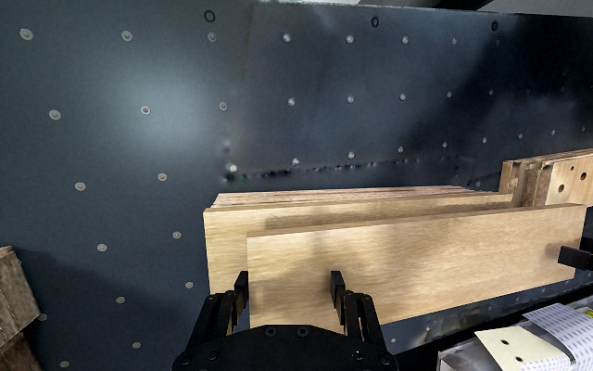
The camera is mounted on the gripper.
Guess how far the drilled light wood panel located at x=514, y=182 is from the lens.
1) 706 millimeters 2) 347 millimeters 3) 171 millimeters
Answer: 2) 347 millimeters
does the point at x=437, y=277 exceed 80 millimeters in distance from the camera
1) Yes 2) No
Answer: 1) Yes
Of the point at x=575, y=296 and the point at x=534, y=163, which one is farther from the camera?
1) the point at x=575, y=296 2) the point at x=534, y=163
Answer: 1) the point at x=575, y=296
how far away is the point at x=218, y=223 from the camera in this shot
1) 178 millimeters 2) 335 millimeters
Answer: 1) 178 millimeters
